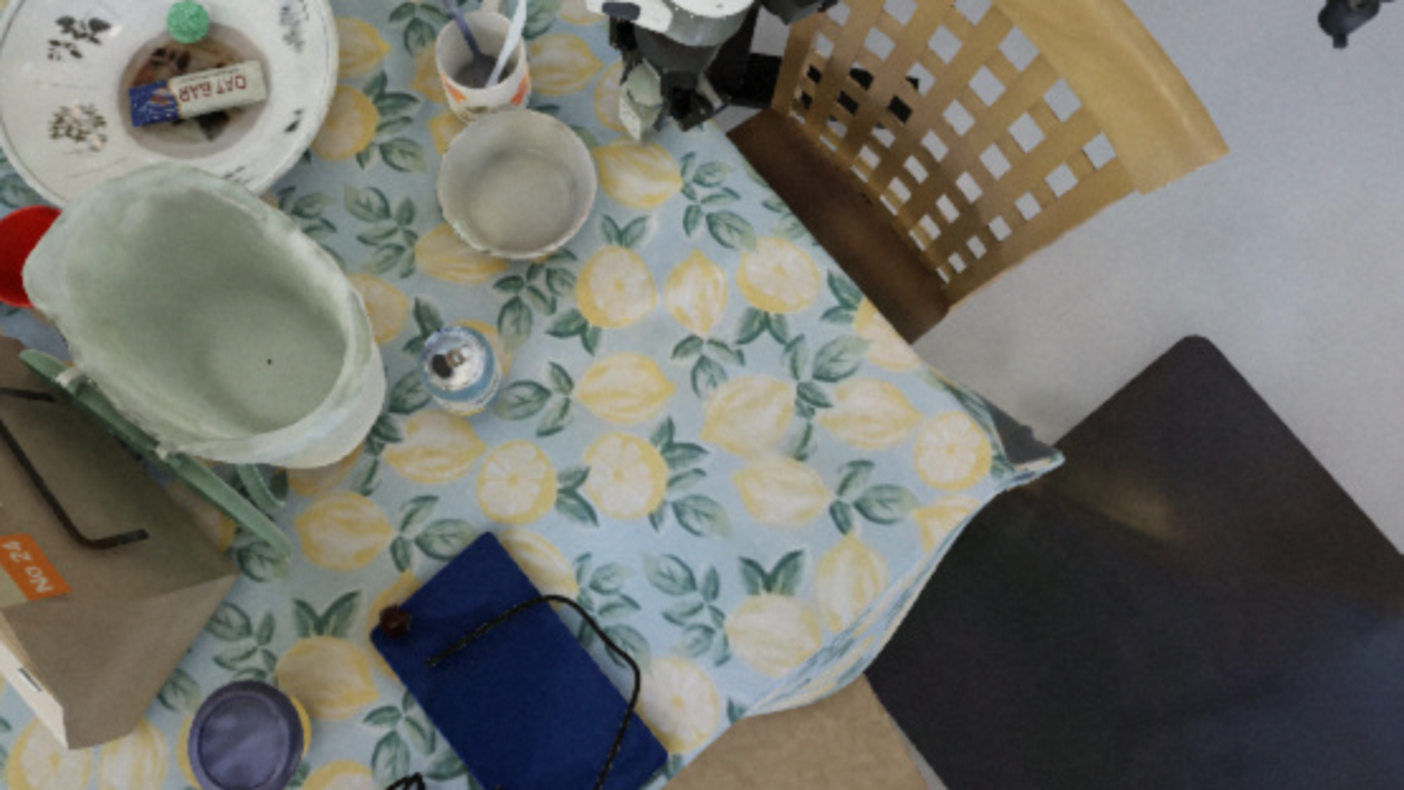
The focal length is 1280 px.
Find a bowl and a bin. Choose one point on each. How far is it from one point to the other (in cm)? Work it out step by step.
Bowl: pixel (524, 196), depth ≈ 123.4 cm
Bin: pixel (165, 360), depth ≈ 113.0 cm
Gap across the image ≈ 34.4 cm
Depth gap = 123.4 - 113.0 = 10.4 cm
Straight-line distance = √(gap across the image² + depth gap²) = √(34.4² + 10.4²) = 35.9 cm
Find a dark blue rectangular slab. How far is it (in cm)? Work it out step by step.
Location: (545, 768)
Edge pixels: (445, 740), (576, 640)
Span in pixels = √((576 - 445)² + (740 - 640)²) = 165 px
Actual span ≈ 13.6 cm
Depth = focal length · actual span / span in pixels = 1280 · 13.6 / 165 = 105.5 cm
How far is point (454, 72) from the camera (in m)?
1.27
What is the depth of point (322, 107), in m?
1.20
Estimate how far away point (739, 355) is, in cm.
119.1
